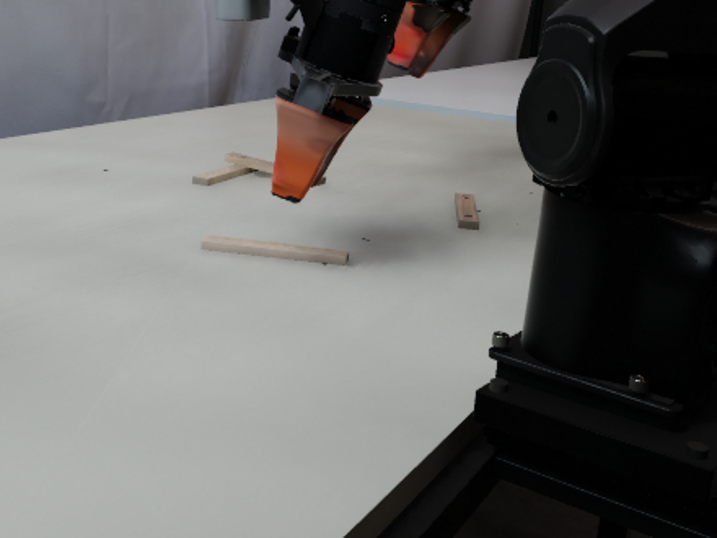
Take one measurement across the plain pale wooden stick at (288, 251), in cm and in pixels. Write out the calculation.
True size: about 11.0 cm
Edge pixels: (202, 242), (348, 258)
Size in the image = sqrt((348 - 202)^2 + (258 - 242)^2) = 147 px
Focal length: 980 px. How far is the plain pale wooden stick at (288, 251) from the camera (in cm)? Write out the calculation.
Depth = focal length * true size / size in the image = 980 * 11.0 / 147 = 73.3 cm
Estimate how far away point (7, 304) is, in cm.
59.1
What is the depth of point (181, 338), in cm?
55.6
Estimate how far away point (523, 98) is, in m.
0.463
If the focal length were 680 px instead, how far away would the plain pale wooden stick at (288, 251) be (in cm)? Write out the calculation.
Depth = focal length * true size / size in the image = 680 * 11.0 / 147 = 50.9 cm
